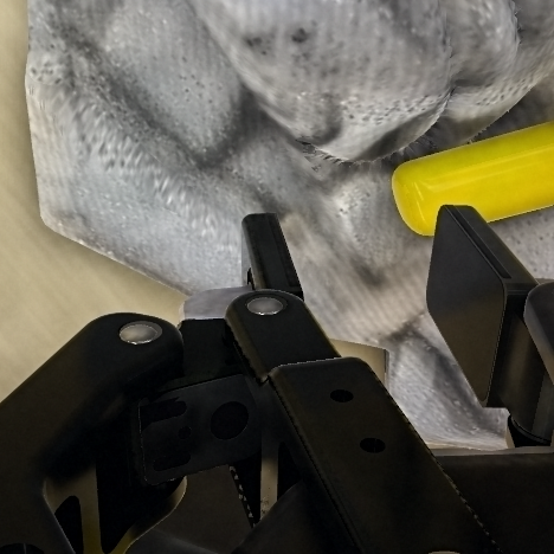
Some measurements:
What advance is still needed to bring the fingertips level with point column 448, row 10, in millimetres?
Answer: Point column 448, row 10 is 39 millimetres ahead.
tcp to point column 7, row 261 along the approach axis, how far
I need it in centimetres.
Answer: Around 9.2 centimetres forward.
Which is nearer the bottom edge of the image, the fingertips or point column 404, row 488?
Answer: Point column 404, row 488 is nearer the bottom of the image than the fingertips.
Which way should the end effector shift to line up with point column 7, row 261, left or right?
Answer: left
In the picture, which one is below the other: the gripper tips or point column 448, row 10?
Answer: In the picture, the gripper tips are below point column 448, row 10.
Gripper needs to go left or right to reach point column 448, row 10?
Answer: The answer is right.
